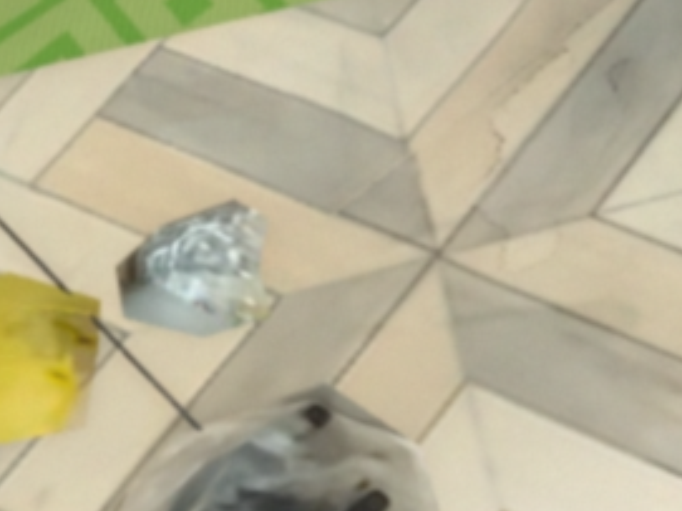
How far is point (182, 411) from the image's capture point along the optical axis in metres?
1.12

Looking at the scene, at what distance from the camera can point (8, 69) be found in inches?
51.18

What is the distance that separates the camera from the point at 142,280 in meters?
1.17

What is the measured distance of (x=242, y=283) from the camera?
3.806 ft

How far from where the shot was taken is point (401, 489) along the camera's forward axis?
1.06 meters
